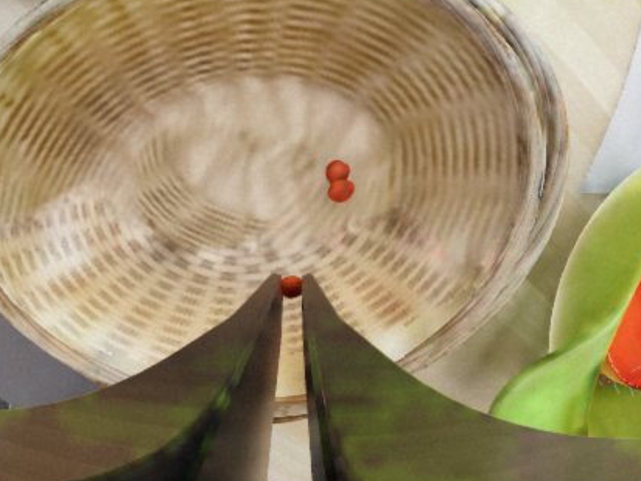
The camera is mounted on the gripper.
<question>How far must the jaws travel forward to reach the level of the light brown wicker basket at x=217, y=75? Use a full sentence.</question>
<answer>The approach-axis offset between the TCP and the light brown wicker basket at x=217, y=75 is 7.5 centimetres.</answer>
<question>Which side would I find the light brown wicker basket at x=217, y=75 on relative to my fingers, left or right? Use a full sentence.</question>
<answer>Compared with the jaws, the light brown wicker basket at x=217, y=75 is off to the left.</answer>
